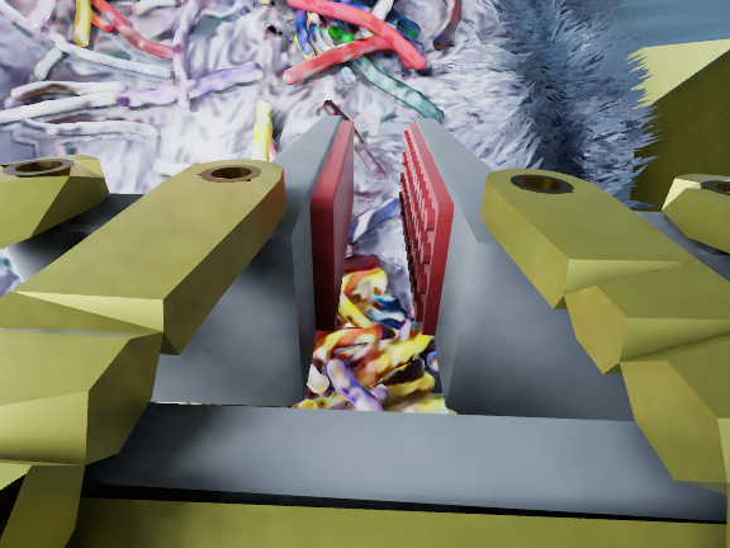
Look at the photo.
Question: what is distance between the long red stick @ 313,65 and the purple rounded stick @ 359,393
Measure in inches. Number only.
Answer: 6.2

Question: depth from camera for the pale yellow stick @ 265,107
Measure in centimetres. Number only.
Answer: 19.3

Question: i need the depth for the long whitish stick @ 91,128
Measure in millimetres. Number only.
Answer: 201

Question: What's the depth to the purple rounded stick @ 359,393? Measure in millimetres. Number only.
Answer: 160

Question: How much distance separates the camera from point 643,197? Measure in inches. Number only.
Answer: 17.8

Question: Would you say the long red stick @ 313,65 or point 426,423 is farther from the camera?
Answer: long red stick @ 313,65

